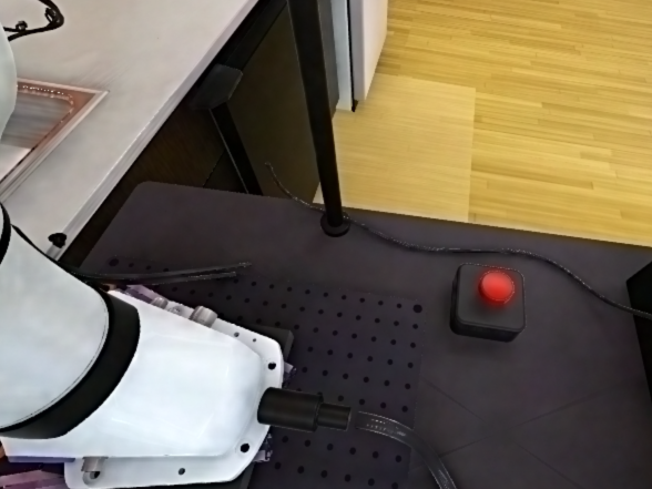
### From this vantage point, how far off is pixel x=288, y=153?
[1] 0.32 metres
[2] 0.63 metres
[3] 1.25 metres
[4] 0.16 metres
3

### Pixel x=242, y=151 is how far from the camera?
[1] 0.42 metres
[2] 0.64 metres
[3] 0.97 metres
[4] 1.48 metres
3

### Camera-to-pixel x=153, y=403 range?
[1] 0.49 metres
[2] 0.31 metres
2

### In terms of distance from the camera, does pixel x=506, y=209 exceed pixel x=209, y=136?
[1] No
[2] Yes
2

### Depth reading at pixel x=456, y=120?
[1] 6.44 metres
[2] 1.92 metres
[3] 3.52 metres
[4] 1.05 metres
2

### Now find how far pixel x=242, y=151 is from pixel x=415, y=196.
[1] 1.35 metres
[2] 0.95 metres
2

### Estimate how far from the lens pixel x=415, y=196 is.
[1] 0.63 metres
[2] 1.65 metres
[3] 1.02 metres
2

